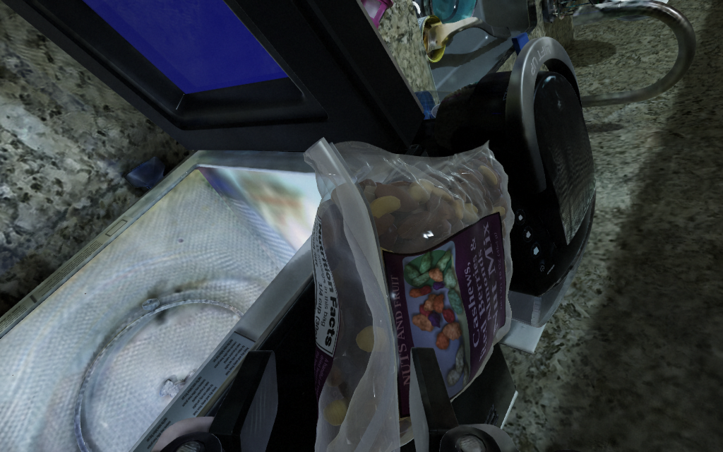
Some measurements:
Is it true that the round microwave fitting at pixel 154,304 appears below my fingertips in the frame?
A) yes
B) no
B
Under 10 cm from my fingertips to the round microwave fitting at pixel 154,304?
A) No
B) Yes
A
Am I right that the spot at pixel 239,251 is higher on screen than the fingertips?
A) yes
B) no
A
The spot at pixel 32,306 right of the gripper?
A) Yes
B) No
B
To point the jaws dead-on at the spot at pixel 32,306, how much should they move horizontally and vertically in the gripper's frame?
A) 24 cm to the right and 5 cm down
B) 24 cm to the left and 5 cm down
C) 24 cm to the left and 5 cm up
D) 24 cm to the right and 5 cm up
B
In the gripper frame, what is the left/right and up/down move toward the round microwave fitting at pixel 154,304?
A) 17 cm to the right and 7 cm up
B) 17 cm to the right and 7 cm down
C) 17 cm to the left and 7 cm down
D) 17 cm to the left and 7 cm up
C
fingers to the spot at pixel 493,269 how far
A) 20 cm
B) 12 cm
B
